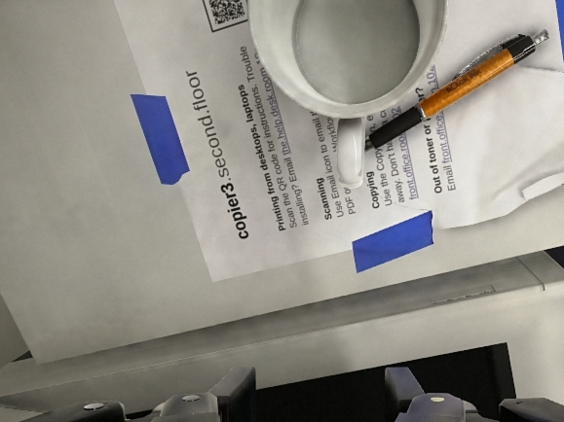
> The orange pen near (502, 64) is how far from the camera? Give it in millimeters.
Roughly 293 millimeters.
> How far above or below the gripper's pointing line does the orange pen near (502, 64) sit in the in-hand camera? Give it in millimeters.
165 millimeters up relative to the gripper axis.
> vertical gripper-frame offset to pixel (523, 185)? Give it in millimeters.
Move 95 millimeters up.
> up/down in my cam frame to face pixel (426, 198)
It has to go up to point at pixel (426, 198).
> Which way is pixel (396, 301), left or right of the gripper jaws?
Right, judging by the image.
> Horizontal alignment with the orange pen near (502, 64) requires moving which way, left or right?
The orange pen near (502, 64)? right.
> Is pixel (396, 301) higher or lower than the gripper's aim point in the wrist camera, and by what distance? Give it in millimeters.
It's 12 millimeters up.
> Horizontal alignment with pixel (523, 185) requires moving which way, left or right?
Right, I think.
